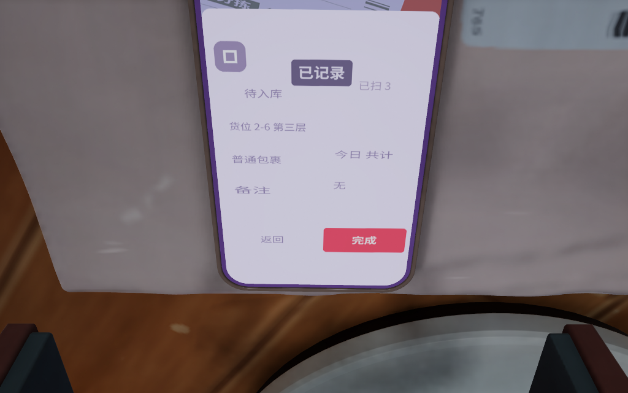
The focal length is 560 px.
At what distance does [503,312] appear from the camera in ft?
1.047

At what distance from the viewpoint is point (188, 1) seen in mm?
163

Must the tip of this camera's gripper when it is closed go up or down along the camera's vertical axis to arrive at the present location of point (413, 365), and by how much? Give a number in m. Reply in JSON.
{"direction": "down", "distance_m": 0.072}

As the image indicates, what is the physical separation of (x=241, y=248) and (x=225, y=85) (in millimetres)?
66

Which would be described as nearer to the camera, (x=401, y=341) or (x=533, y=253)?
(x=533, y=253)

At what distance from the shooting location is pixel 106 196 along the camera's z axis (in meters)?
0.215

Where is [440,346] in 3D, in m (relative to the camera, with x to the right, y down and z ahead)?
(0.068, 0.081, 0.302)

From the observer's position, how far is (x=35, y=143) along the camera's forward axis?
7.95 inches

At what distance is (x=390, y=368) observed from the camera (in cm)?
31.1

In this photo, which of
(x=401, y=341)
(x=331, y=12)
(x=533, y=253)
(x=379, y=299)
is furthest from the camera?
(x=379, y=299)

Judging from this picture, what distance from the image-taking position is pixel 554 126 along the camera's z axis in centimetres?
19.6

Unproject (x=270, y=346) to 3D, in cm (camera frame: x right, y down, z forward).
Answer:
(-2.8, 9.5, 35.5)

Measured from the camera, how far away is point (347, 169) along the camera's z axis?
195mm

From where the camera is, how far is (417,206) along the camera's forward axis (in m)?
0.203

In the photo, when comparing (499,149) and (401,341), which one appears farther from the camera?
(401,341)

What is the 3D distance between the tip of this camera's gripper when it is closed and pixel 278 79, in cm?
9.3

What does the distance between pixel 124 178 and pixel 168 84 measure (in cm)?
4.4

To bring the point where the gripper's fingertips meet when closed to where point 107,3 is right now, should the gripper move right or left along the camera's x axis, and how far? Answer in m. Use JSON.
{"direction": "left", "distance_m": 0.062}

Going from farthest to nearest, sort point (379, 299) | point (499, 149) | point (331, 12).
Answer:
point (379, 299), point (499, 149), point (331, 12)

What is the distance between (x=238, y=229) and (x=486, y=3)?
0.377 feet

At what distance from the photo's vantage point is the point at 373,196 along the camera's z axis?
20.1cm

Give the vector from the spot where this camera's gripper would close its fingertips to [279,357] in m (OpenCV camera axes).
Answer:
(-0.020, 0.082, 0.256)

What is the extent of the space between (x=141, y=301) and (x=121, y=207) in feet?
0.437

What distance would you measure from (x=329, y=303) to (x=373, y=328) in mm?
30

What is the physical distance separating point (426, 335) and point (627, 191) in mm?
135

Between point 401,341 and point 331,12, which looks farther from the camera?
point 401,341

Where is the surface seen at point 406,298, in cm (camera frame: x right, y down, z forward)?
(5.5, 6.0, 33.1)
